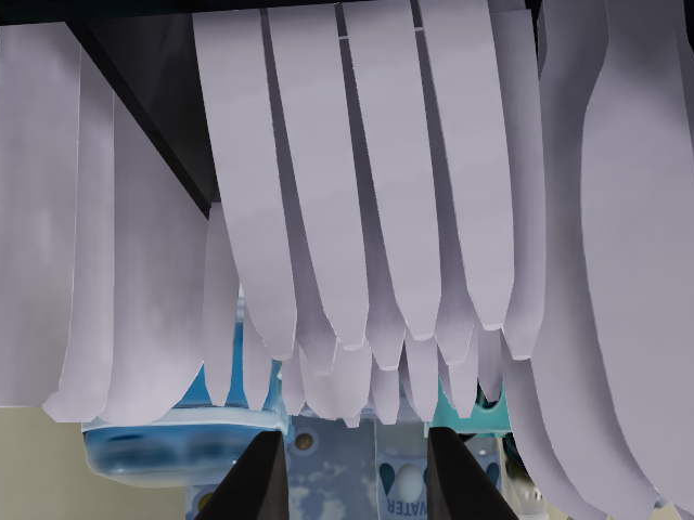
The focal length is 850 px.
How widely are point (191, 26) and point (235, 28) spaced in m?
0.054

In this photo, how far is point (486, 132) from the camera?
7.2 cm

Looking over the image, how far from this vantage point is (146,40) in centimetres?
10.3

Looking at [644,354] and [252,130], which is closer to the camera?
[252,130]

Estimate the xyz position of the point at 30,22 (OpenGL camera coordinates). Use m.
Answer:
(-0.028, 0.021, -0.076)

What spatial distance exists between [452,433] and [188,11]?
6.0 centimetres

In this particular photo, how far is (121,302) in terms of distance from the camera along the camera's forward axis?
139 mm

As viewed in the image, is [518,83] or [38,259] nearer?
[518,83]

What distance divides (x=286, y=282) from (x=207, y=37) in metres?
0.023

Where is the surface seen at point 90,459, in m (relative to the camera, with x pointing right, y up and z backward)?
(-0.229, -0.179, -0.762)

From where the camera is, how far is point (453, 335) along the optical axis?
0.249ft

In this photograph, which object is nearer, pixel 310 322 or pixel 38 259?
pixel 310 322

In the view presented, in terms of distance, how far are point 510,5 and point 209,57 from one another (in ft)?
0.094

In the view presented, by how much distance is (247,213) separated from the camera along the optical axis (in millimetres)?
72

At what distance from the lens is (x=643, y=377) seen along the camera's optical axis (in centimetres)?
13.3

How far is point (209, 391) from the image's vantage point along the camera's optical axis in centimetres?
13.5

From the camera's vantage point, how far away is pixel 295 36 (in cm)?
7.5
